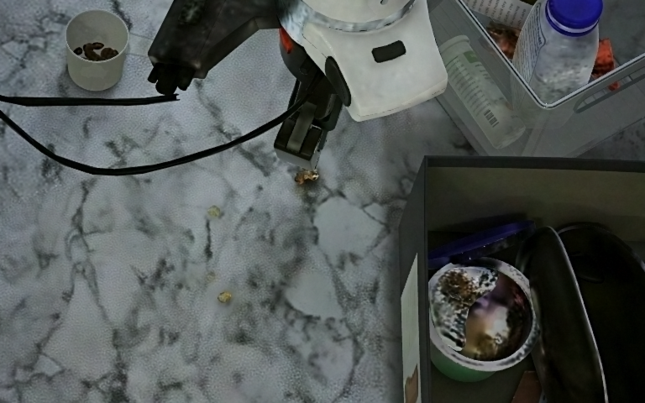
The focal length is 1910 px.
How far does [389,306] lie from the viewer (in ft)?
4.56

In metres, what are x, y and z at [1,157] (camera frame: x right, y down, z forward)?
(-0.237, -0.033, 1.407)

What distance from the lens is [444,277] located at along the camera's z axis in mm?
1322

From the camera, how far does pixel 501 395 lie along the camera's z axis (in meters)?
1.36

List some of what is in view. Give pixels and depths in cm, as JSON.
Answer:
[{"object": "small translucent container", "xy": [92, 61], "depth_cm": 139.8}, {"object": "blue round lid", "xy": [498, 240], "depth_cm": 132.4}]

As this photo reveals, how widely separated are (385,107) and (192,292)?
273 millimetres

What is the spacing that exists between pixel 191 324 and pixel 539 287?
24.9cm

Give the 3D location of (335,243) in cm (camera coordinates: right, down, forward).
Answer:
(1.0, 3.1, 140.8)

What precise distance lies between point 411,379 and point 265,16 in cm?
27.6

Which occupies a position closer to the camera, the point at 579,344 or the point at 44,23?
the point at 579,344

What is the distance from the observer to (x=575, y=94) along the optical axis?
4.382ft

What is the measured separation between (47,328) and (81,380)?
46 mm

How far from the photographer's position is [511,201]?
137.4 cm

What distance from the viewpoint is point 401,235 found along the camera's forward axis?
1.39m

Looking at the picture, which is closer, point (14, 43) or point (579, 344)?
point (579, 344)

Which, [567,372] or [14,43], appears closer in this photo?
[567,372]

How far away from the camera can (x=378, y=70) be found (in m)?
1.17

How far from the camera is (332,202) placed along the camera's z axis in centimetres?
142.3
